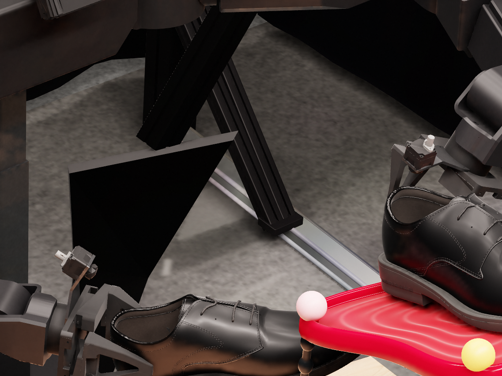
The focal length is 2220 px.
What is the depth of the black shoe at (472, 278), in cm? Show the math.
Real span ≈ 12.4 cm
Edges: (467, 323), (482, 201)
Span in the image = √((482 − 467)² + (323 − 201)²) = 123 px
Depth = focal length × real span ÷ span in the image = 2220 × 12.4 ÷ 123 = 223.8 cm
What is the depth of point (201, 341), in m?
2.357
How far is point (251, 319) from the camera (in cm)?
236.0
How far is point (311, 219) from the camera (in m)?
4.125
